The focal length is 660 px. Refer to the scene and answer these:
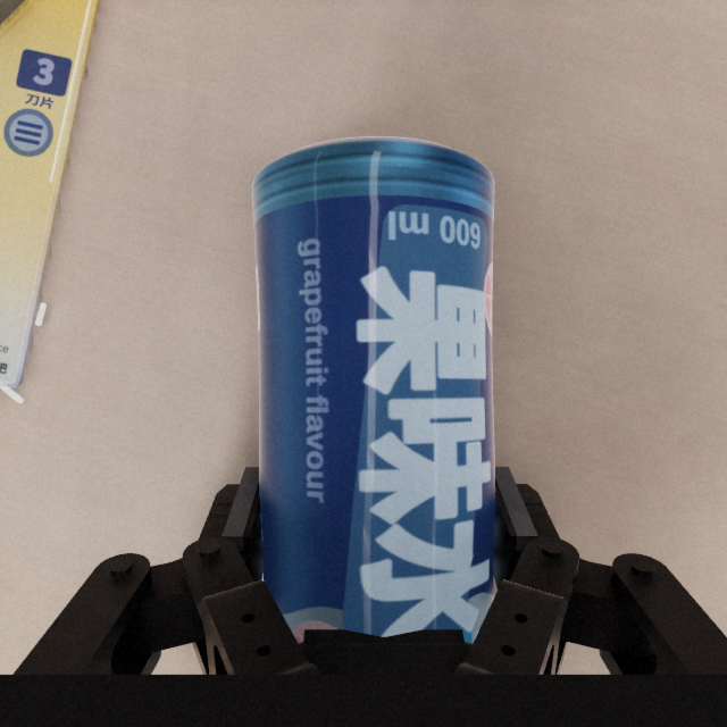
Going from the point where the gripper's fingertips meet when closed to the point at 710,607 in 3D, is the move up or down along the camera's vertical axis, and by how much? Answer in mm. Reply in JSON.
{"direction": "down", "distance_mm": 46}

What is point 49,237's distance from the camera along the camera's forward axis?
0.714ft

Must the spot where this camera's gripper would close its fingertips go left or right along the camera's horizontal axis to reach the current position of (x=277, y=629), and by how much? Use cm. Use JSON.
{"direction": "left", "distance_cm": 2.0}

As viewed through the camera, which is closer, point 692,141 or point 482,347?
point 482,347

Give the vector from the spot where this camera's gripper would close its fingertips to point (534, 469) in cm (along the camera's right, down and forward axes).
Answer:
(5.5, -0.2, 3.4)

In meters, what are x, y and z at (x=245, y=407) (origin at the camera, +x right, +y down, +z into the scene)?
(-0.040, 0.015, 0.223)

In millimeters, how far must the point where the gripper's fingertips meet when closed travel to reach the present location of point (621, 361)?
102

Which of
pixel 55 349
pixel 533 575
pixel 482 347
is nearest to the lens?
pixel 533 575

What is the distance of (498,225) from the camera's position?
228 mm

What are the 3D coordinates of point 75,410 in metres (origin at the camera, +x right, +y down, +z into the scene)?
(-0.096, 0.016, 0.220)

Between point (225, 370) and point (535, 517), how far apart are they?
112mm

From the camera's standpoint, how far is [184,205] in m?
0.222

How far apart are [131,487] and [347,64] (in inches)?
6.36

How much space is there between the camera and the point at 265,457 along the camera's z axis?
0.549 feet

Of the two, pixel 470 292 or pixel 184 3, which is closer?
pixel 470 292

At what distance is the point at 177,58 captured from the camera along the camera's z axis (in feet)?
0.729

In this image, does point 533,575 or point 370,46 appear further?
point 370,46

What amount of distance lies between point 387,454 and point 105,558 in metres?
0.124

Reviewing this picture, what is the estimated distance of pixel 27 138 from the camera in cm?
21.7

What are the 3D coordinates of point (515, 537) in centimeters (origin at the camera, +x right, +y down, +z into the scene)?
(3.6, 4.2, 15.7)

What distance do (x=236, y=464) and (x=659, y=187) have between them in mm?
176

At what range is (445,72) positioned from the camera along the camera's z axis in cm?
22.7

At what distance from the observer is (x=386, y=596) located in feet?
0.490

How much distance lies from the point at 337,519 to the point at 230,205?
0.399 ft

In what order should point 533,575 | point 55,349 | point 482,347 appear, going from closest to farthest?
point 533,575
point 482,347
point 55,349

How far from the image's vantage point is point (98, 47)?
0.221m

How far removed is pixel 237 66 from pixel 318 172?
94 millimetres
